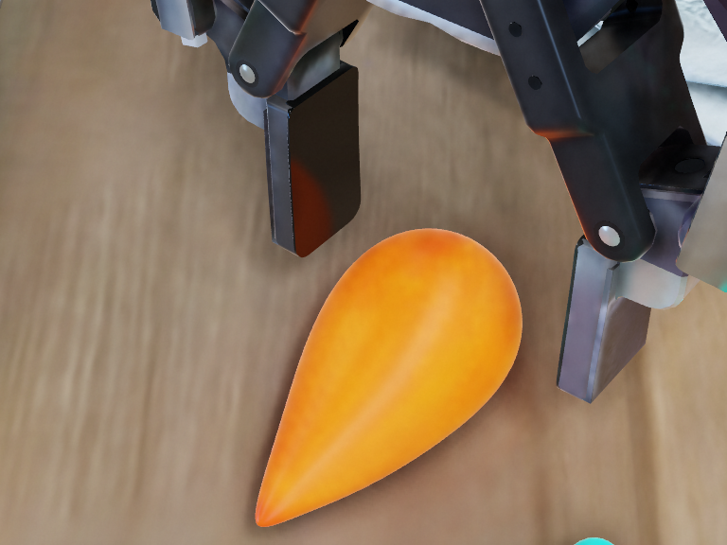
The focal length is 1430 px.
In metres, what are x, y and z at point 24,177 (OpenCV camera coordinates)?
(-0.083, -0.023, 0.351)

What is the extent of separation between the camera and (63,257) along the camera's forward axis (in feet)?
1.093

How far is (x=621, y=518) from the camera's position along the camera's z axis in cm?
27.7

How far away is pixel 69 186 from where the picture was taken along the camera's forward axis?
1.141 feet

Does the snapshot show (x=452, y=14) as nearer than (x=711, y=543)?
Yes

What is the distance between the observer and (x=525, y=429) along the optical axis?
0.292 m

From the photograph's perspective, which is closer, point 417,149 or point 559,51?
point 559,51

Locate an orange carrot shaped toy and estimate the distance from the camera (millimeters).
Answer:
(432,297), 281 millimeters

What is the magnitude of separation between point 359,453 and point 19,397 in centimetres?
8.1

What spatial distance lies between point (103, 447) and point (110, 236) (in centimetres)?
5.9

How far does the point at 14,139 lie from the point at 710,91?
0.559 ft

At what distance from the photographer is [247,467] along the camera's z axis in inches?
11.49

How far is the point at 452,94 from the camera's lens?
14.05 inches

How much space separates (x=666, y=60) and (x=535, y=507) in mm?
94

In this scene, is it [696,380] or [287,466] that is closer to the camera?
[287,466]

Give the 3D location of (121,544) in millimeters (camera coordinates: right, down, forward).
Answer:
(-48, 54, 283)

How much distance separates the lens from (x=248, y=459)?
0.293 metres

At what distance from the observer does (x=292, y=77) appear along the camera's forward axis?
0.900ft
